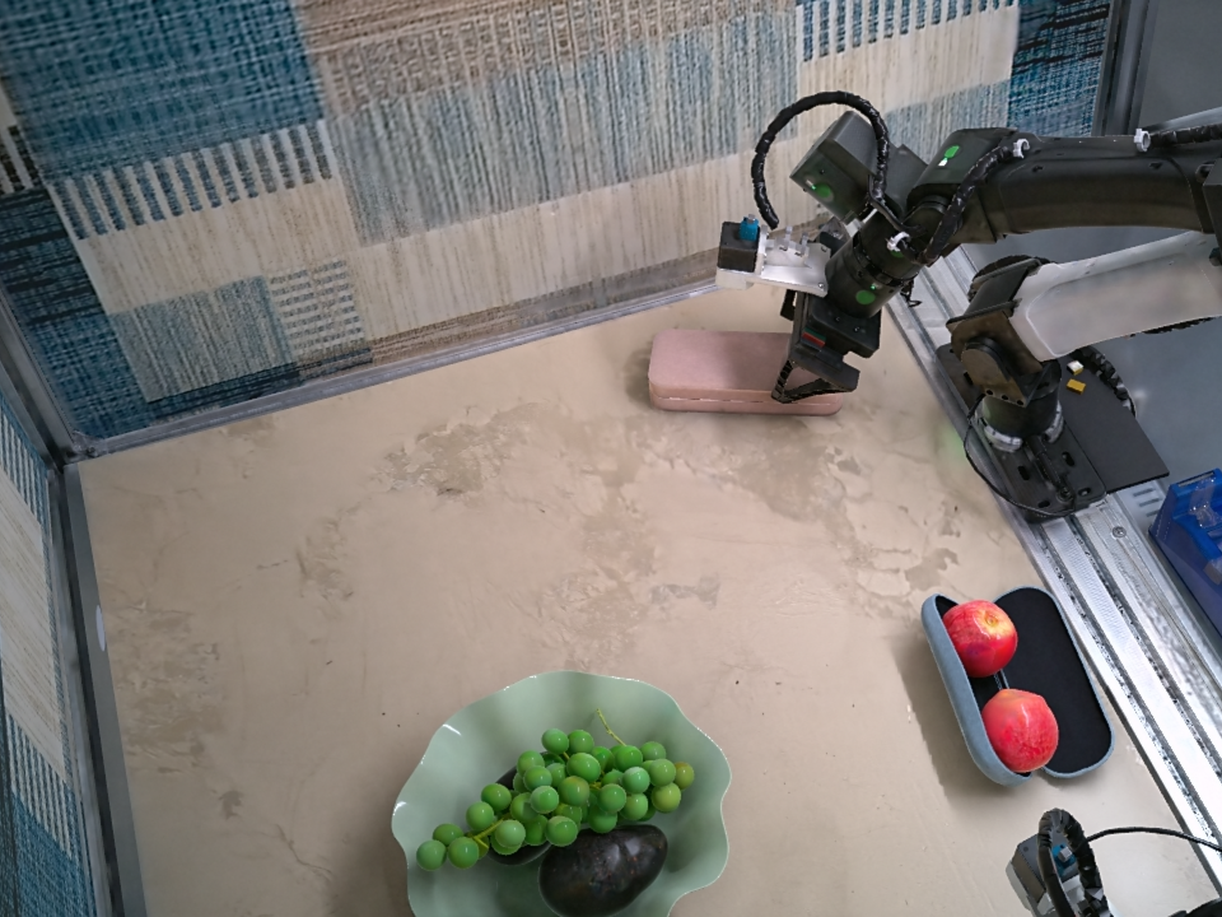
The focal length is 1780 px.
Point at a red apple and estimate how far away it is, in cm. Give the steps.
Location: (983, 623)
Edges: (968, 602), (999, 669)
Size in the image = √((999 - 968)² + (669 - 602)²) = 74 px
Actual size ≈ 5.4 cm
Depth = focal length · actual size / size in the image = 1780 · 5.4 / 74 = 129.9 cm
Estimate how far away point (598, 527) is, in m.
1.443
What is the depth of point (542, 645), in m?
1.371
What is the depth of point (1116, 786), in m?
1.282
